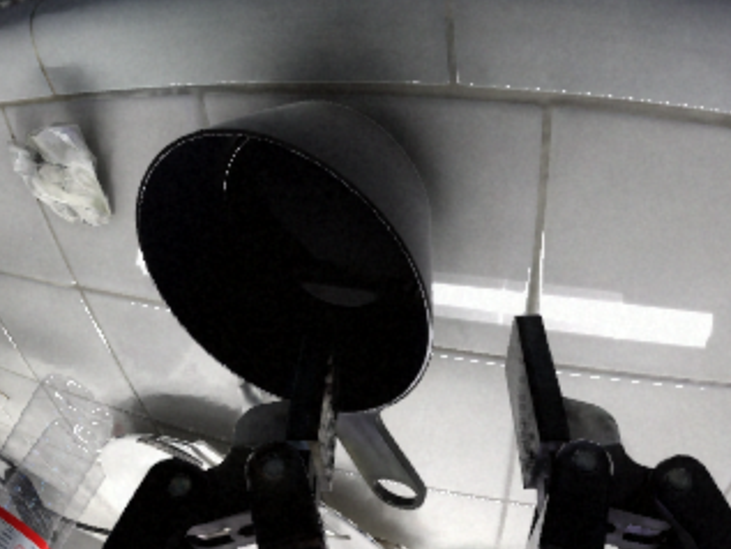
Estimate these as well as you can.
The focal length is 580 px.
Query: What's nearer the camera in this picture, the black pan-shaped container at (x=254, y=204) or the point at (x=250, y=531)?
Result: the point at (x=250, y=531)
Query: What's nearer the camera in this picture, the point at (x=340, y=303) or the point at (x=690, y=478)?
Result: the point at (x=690, y=478)
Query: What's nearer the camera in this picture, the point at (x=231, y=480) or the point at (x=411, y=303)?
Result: the point at (x=231, y=480)
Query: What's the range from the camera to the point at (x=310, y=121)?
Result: 14.1 cm
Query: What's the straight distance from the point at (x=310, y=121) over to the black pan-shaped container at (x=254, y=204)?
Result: 5.1 cm
